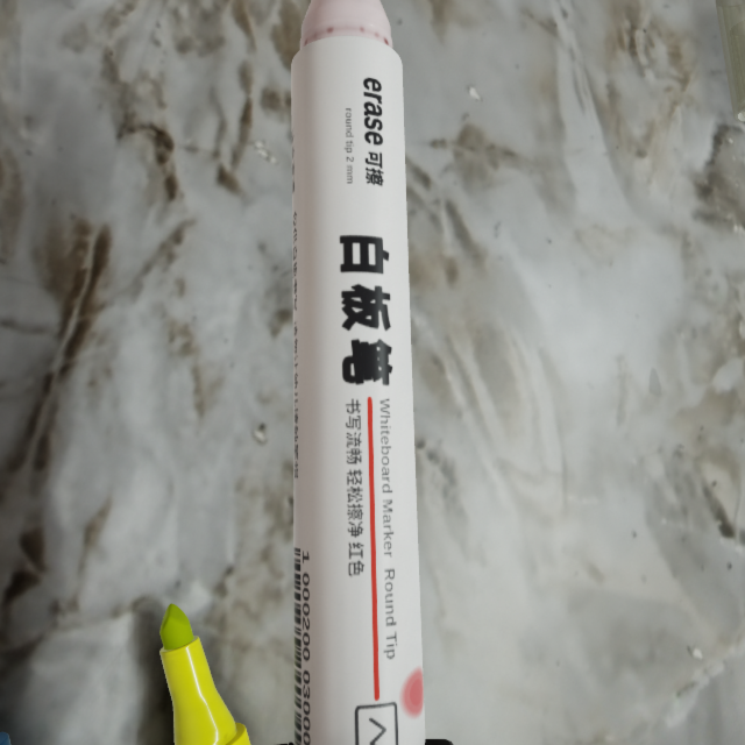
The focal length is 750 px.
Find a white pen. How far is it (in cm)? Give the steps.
Position in the image: (336, 525)
Edges: (293, 372), (412, 372)
Size in pixels = 412 - 293 = 119 px
Physical size: about 1.5 cm
Distance from the camera = focal length * physical size / size in pixels = 750 * 1.5 / 119 = 9.5 cm
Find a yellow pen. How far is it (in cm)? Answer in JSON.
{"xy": [186, 682], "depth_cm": 13.9}
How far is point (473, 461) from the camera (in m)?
0.18
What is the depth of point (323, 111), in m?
0.10
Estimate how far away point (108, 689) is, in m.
0.15
